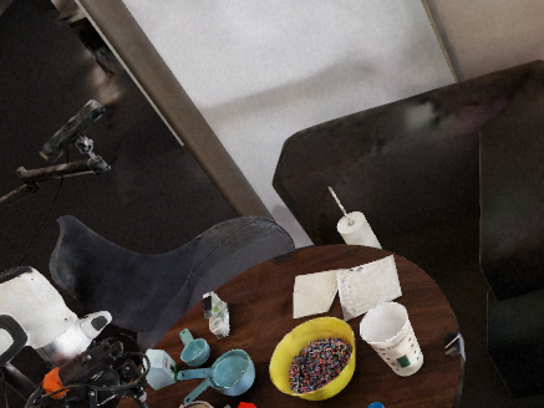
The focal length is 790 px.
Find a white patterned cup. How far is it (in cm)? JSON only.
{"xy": [384, 337], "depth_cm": 143.4}
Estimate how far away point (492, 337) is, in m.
2.053
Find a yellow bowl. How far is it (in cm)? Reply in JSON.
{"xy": [290, 348], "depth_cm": 153.2}
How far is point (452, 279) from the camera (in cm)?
257.6
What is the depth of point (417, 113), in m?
2.591
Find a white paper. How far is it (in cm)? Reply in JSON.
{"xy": [306, 294], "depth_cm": 168.9}
